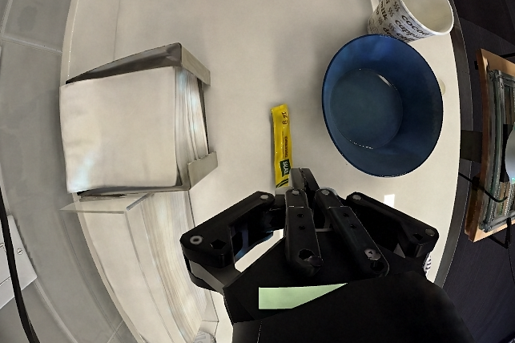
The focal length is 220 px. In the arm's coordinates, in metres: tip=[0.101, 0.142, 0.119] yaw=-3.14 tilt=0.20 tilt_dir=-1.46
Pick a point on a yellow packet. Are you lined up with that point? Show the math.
Yellow packet: at (280, 123)
Spot straight below the gripper: (285, 156)
Offset right in the image ≈ -0.009 m
Offset up in the image ≈ 0.045 m
Image right, in the arm's axes = (cos(yaw), sin(yaw)) = (cos(-3.14), sin(-3.14)) = (-1.000, -0.002)
Image up, in the arm's axes = (-sin(yaw), cos(yaw)) = (0.002, -1.000)
Move = offset right × image right + offset up × image up = -0.009 × (-1.000, -0.002) + 0.045 × (0.002, -1.000) = (0.009, -0.045) m
Target = tip + move = (0.101, 0.142) + (0.009, -0.045) = (0.110, 0.097) m
Distance to move = √(0.009² + (-0.045)²) = 0.046 m
Lined up (within 0.02 m)? 0.046 ≥ 0.02, so no
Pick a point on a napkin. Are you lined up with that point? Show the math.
Napkin: at (111, 131)
Spot straight below the gripper: (285, 156)
Offset right in the image ≈ -0.194 m
Offset up in the image ≈ 0.037 m
Image right, in the arm's axes = (cos(yaw), sin(yaw)) = (cos(-3.14), sin(-3.14)) = (-1.000, -0.002)
Image up, in the arm's axes = (-sin(yaw), cos(yaw)) = (0.002, -1.000)
Move = offset right × image right + offset up × image up = -0.194 × (-1.000, -0.002) + 0.037 × (0.002, -1.000) = (0.194, -0.037) m
Target = tip + move = (0.101, 0.142) + (0.194, -0.037) = (0.295, 0.105) m
Distance to move = √(0.194² + (-0.037)²) = 0.197 m
Lined up (within 0.02 m)? 0.197 ≥ 0.02, so no
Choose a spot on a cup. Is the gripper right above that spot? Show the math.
Cup: at (426, 3)
Spot straight below the gripper: (285, 156)
Offset right in the image ≈ 0.178 m
Offset up in the image ≈ 0.227 m
Image right, in the arm's axes = (cos(yaw), sin(yaw)) = (cos(-3.14), sin(-3.14)) = (-1.000, -0.002)
Image up, in the arm's axes = (-sin(yaw), cos(yaw)) = (0.002, -1.000)
Move = offset right × image right + offset up × image up = 0.178 × (-1.000, -0.002) + 0.227 × (0.002, -1.000) = (-0.178, -0.227) m
Target = tip + move = (0.101, 0.142) + (-0.178, -0.227) = (-0.077, -0.085) m
Distance to move = √((-0.178)² + (-0.227)²) = 0.288 m
Lined up (within 0.02 m)? 0.288 ≥ 0.02, so no
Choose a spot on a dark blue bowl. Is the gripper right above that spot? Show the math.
Dark blue bowl: at (367, 78)
Spot straight below the gripper: (285, 156)
Offset right in the image ≈ 0.113 m
Offset up in the image ≈ 0.119 m
Image right, in the arm's axes = (cos(yaw), sin(yaw)) = (cos(-3.14), sin(-3.14)) = (-1.000, -0.002)
Image up, in the arm's axes = (-sin(yaw), cos(yaw)) = (0.002, -1.000)
Move = offset right × image right + offset up × image up = 0.113 × (-1.000, -0.002) + 0.119 × (0.002, -1.000) = (-0.113, -0.119) m
Target = tip + move = (0.101, 0.142) + (-0.113, -0.119) = (-0.012, 0.023) m
Distance to move = √((-0.113)² + (-0.119)²) = 0.164 m
Lined up (within 0.02 m)? 0.164 ≥ 0.02, so no
